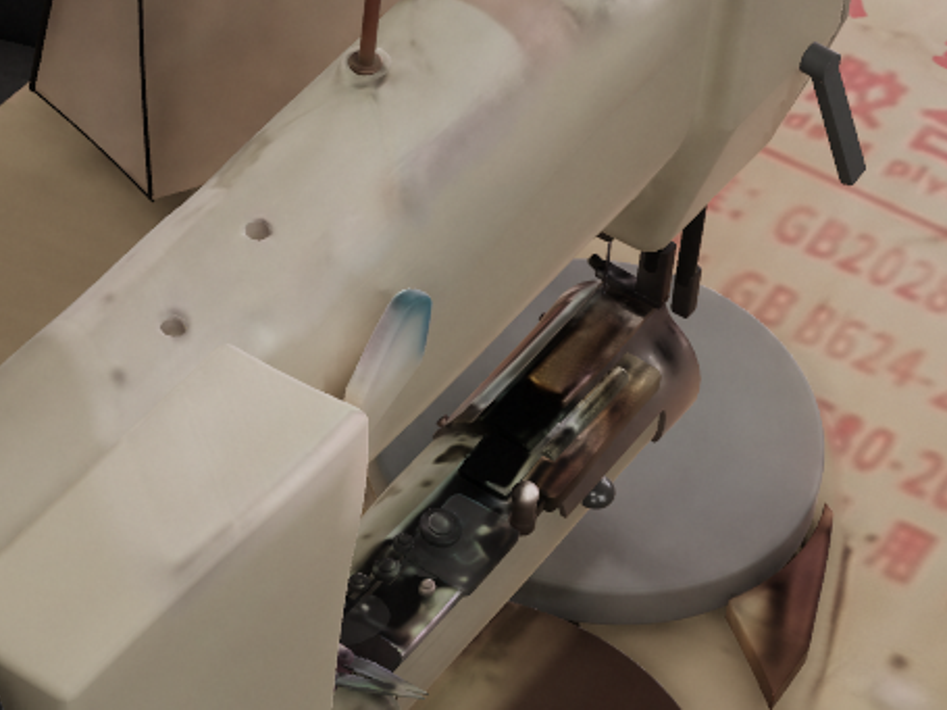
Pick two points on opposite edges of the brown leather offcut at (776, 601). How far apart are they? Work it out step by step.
Actual size ≈ 3.1 cm
Edges: (741, 594), (817, 610)
Size in pixels = √((817 − 741)² + (610 − 594)²) = 78 px
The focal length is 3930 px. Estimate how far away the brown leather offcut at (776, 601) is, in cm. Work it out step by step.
Depth = focal length × actual size ÷ size in pixels = 3930 × 3.1 ÷ 78 = 156.2 cm
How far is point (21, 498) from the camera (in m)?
1.09
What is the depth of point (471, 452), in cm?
142.5
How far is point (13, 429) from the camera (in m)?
1.10
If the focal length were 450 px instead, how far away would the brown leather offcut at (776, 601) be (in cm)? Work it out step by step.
Depth = focal length × actual size ÷ size in pixels = 450 × 3.1 ÷ 78 = 17.9 cm
